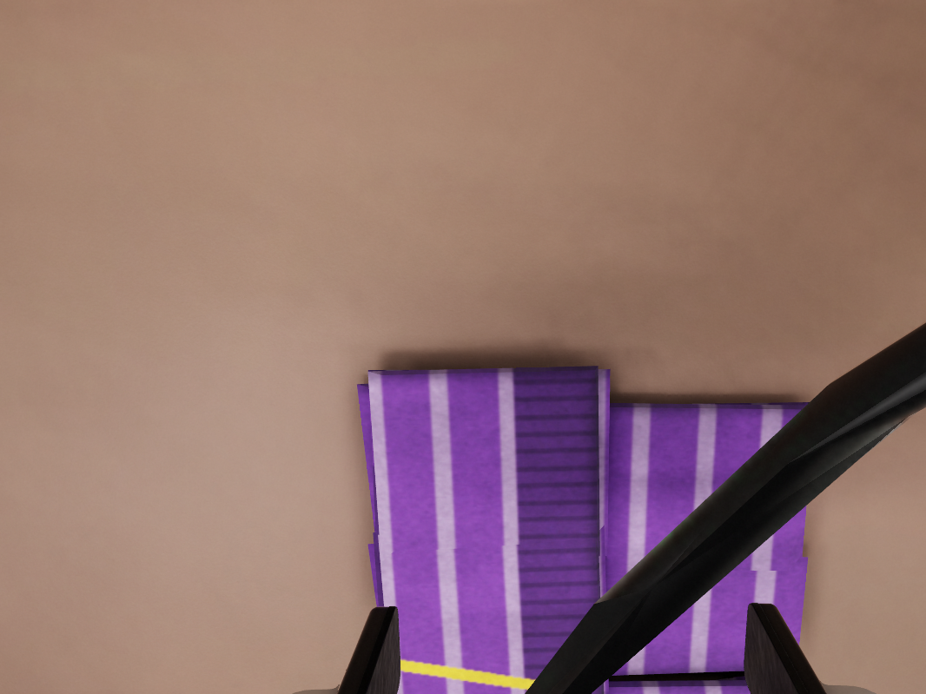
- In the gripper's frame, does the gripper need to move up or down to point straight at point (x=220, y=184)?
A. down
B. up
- B
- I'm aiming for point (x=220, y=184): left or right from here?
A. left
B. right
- A
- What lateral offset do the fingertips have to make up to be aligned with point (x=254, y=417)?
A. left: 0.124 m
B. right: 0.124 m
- A
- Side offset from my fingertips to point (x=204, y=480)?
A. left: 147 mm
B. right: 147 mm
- A
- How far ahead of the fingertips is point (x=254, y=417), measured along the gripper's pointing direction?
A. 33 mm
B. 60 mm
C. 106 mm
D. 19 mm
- C
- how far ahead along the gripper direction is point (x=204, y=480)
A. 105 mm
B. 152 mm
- A
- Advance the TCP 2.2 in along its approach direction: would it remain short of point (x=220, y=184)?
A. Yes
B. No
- A
